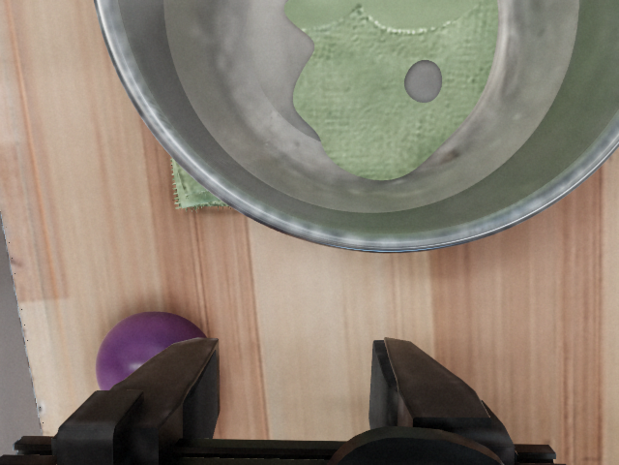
Operator: the green cloth at (x=355, y=129) less than 6 inches from the end effector fingertips
Write 1 for yes and 0 for no.
Robot: 1
Operator: the spot at (x=237, y=47) less than 1.5 inches from the end effector fingertips
Write 1 for yes and 0 for no.
Robot: 0
Operator: the spot at (x=460, y=165) less than 1.6 inches from the end effector fingertips
Write 1 for yes and 0 for no.
Robot: 0
Operator: the spot at (x=431, y=4) less than 2.2 inches from the end effector fingertips
Write 1 for yes and 0 for no.
Robot: 0
